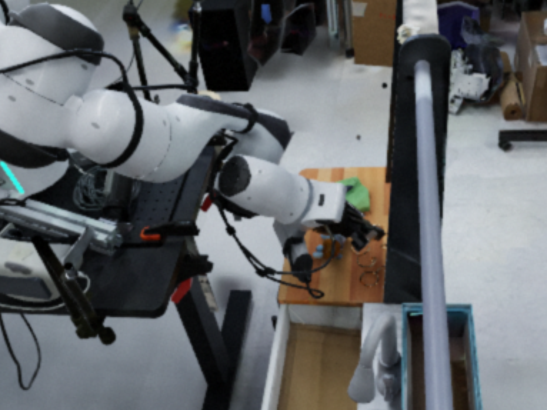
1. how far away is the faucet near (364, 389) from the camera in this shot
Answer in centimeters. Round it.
80 cm
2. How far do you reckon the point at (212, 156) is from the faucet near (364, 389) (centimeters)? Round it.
62 cm
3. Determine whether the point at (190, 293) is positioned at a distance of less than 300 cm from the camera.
Yep
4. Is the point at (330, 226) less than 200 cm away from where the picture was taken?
Yep
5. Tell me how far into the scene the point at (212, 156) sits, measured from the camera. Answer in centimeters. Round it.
124 cm
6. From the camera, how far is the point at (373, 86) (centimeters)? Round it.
268 cm
